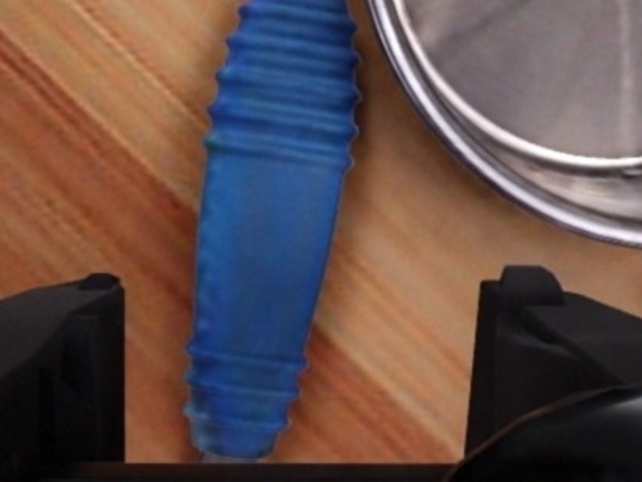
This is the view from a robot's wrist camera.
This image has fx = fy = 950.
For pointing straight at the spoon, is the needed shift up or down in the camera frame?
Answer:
up
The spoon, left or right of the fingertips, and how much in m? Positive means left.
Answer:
0.001
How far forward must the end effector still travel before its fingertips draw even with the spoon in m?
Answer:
0.035
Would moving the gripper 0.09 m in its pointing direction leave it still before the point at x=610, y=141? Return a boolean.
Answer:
false
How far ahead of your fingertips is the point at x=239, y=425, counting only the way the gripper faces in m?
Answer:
0.036
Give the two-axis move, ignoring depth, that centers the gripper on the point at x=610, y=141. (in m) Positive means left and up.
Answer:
-0.055, 0.025
